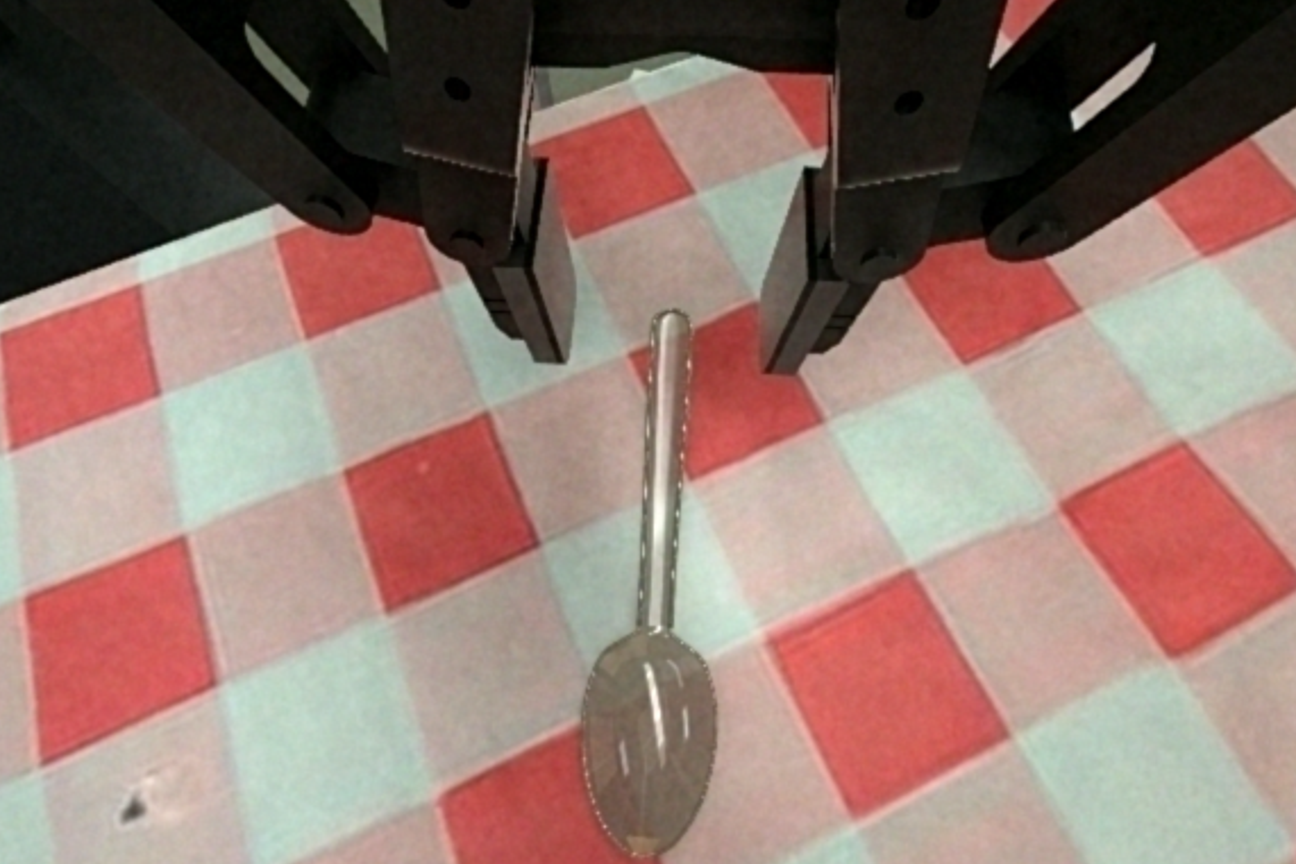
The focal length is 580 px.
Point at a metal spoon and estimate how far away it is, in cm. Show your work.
Location: (638, 685)
Opposite edges: (649, 326), (649, 856)
Size in the image = 856 - 326 = 530 px
True size ≈ 12.1 cm
Depth = focal length * true size / size in the image = 580 * 12.1 / 530 = 13.2 cm
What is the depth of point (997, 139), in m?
0.074
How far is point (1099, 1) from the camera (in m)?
0.066
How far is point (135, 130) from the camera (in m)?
0.291
